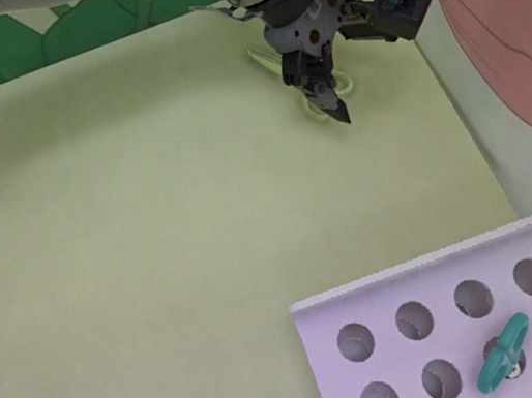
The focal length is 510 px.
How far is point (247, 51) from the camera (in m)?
0.606
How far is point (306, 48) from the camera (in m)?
0.426
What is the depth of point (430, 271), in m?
0.367
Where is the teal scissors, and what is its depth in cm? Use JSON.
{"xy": [502, 363], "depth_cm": 30.7}
